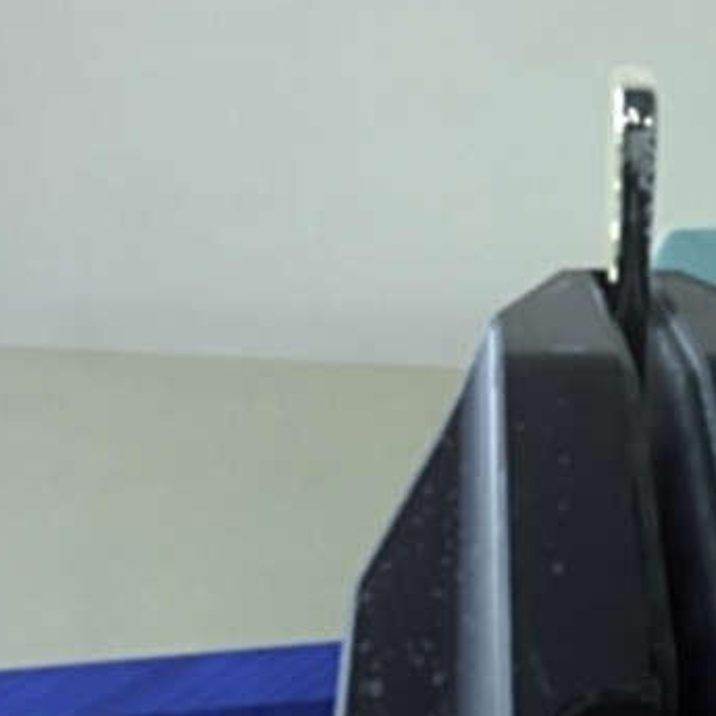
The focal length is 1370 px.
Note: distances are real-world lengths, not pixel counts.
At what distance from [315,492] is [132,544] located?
76 millimetres

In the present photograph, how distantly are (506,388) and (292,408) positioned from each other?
54.7 centimetres

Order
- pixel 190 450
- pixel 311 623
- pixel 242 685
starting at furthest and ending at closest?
pixel 190 450 > pixel 311 623 > pixel 242 685

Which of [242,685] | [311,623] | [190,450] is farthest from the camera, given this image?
[190,450]

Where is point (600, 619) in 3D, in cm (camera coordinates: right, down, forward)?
(1.1, 1.2, 6.3)

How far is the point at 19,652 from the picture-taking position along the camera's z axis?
0.505 m

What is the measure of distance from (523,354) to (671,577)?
18mm

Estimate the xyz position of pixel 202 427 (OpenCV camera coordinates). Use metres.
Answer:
(-0.068, 0.031, 0.615)

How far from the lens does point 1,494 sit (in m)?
0.585

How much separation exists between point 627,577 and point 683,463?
0.051 ft

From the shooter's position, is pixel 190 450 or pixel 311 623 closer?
pixel 311 623

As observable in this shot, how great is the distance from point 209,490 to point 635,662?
0.523 m

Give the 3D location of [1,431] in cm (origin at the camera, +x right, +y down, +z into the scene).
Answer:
(-15.7, 3.3, 62.4)

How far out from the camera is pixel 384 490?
56.8 centimetres

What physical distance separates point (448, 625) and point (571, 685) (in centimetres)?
1.3

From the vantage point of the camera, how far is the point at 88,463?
0.599 meters

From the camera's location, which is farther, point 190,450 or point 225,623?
point 190,450

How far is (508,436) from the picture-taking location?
7.4 cm

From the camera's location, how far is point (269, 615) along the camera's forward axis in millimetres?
511

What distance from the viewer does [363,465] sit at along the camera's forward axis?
583 mm

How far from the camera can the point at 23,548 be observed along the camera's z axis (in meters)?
0.554

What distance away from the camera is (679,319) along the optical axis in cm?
8.9
